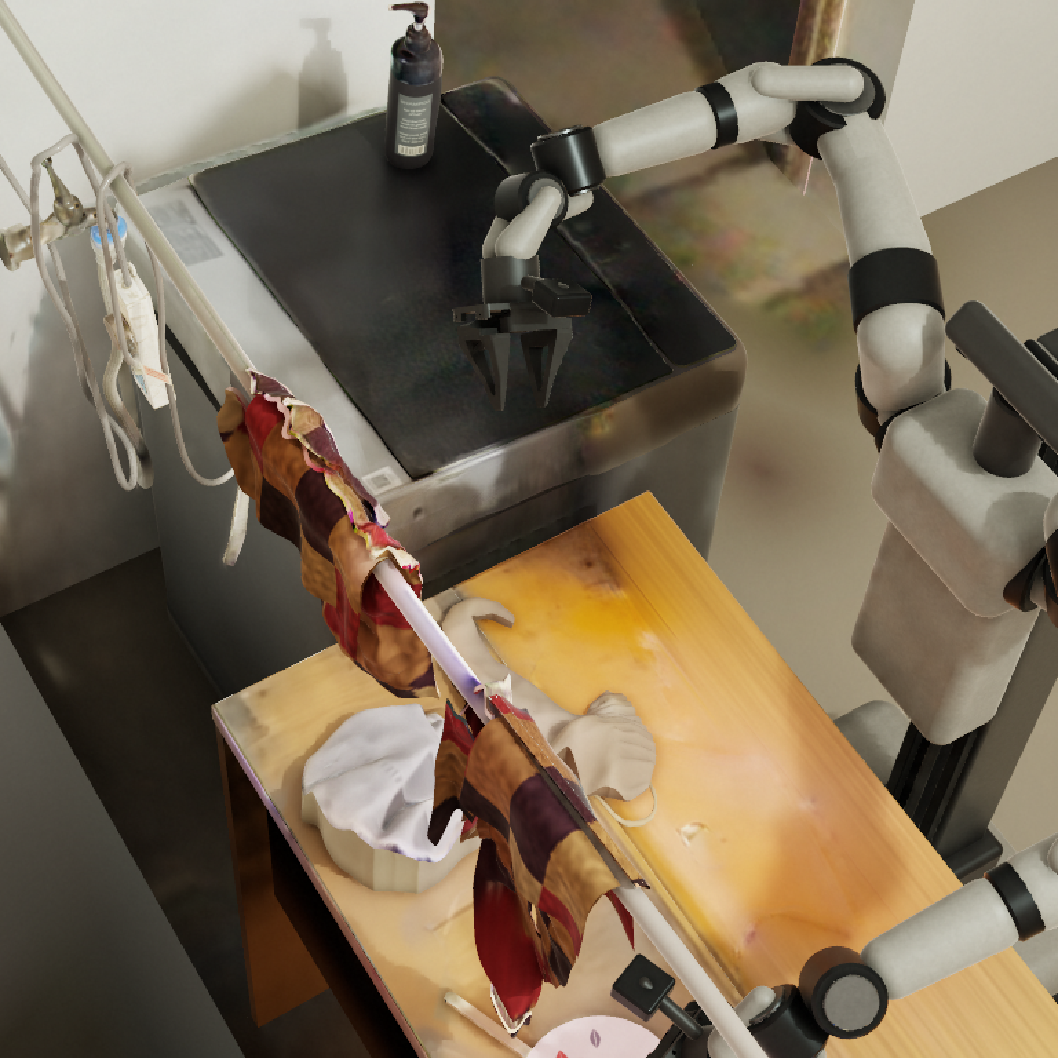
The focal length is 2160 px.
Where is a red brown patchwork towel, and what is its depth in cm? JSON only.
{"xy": [320, 509], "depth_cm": 172.6}
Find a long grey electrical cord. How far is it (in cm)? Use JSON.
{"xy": [72, 321], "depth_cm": 220.3}
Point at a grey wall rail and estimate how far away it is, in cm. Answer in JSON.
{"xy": [723, 1013], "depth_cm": 148.0}
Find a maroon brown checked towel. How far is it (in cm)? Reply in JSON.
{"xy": [532, 825], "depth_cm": 157.5}
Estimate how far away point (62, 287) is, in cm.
224.9
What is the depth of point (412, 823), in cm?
208.2
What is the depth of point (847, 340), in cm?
367.7
